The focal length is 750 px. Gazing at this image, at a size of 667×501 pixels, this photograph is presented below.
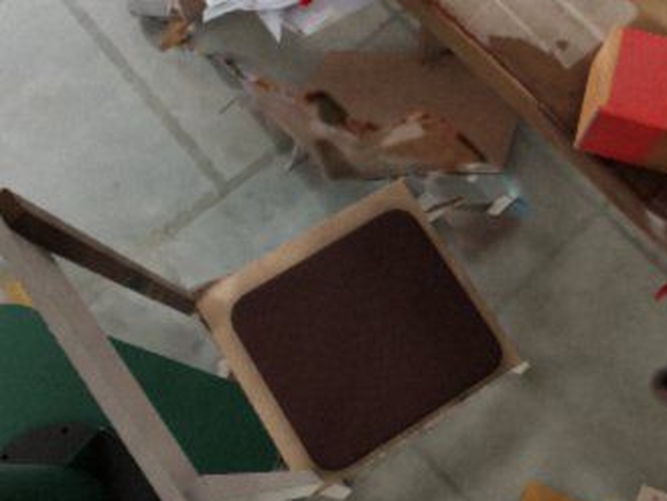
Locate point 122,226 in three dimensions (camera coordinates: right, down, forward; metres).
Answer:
(-0.391, -0.043, 1.443)

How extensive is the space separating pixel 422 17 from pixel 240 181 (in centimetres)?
81.7

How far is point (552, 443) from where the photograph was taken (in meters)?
1.294

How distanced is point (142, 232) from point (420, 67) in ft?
2.053

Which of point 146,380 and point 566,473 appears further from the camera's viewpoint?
point 566,473

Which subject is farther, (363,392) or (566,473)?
(566,473)

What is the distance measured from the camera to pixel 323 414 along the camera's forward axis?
85.6 centimetres

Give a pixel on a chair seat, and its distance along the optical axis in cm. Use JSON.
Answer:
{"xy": [341, 319], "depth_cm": 88.3}

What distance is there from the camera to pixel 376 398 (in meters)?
0.857

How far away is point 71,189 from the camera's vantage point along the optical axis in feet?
4.816

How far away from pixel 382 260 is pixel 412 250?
3.9 centimetres

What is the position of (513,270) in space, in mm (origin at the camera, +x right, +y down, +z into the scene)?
(340, 39, 1389)

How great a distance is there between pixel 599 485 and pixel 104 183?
1.067 m

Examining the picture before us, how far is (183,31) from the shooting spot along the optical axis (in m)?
1.550

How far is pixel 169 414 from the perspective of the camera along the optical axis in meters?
1.087

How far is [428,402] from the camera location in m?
0.856

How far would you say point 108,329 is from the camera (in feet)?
4.547
